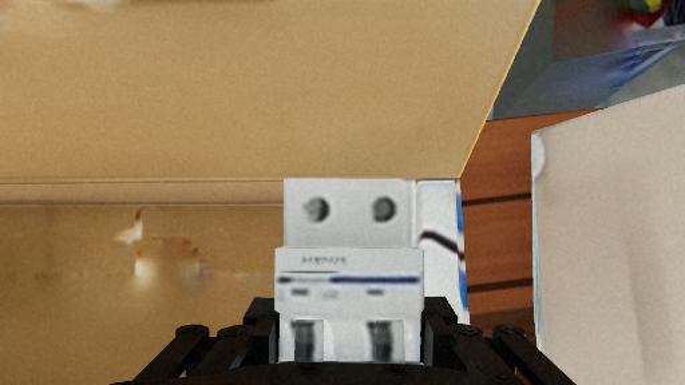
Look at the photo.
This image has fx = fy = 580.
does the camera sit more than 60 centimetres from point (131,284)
no

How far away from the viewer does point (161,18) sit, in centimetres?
13.4 centimetres

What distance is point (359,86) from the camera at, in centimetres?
16.1 centimetres

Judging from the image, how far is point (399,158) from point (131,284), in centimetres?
17.9 centimetres

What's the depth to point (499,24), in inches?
5.4 inches

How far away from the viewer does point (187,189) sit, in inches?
9.4 inches

